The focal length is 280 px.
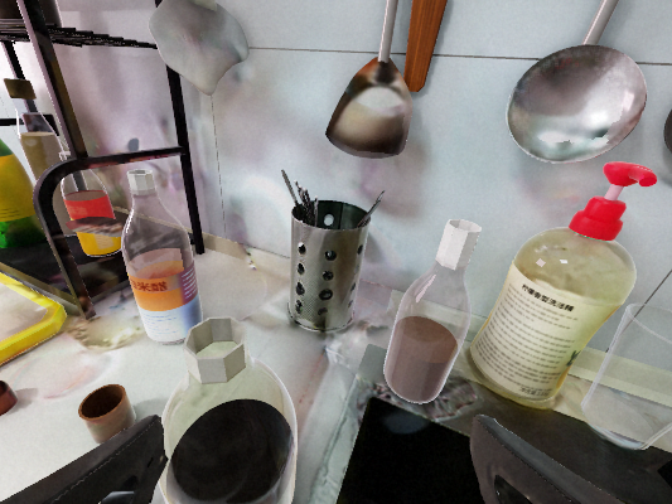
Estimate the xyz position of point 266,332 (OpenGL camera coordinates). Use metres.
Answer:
(-0.096, -0.110, -0.386)

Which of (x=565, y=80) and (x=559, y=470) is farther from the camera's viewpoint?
(x=565, y=80)

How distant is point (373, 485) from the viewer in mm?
376

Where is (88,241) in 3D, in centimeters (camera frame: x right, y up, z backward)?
(-38.5, 1.6, -42.5)

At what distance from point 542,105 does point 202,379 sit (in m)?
0.375

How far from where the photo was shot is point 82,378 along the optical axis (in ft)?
0.978

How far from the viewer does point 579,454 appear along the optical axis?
289 mm

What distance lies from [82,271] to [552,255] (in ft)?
1.953

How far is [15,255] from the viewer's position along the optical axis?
16.73 inches

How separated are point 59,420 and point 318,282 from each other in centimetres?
28.6

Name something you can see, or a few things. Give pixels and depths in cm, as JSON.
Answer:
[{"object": "clear cup", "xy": [648, 398], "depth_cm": 27.1}, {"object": "hanging ladle", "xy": [585, 83], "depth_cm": 27.6}, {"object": "dish soap pump bottle", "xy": [520, 326], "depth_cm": 30.8}, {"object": "glass bottle", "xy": [429, 309], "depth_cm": 26.1}]

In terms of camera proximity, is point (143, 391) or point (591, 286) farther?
point (143, 391)

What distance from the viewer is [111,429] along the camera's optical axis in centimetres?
24.0

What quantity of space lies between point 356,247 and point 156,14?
0.348 metres

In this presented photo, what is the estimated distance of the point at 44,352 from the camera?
0.321 meters

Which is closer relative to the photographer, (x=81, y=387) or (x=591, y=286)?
(x=591, y=286)

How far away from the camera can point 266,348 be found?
361mm

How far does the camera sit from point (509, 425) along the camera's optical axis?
0.307m
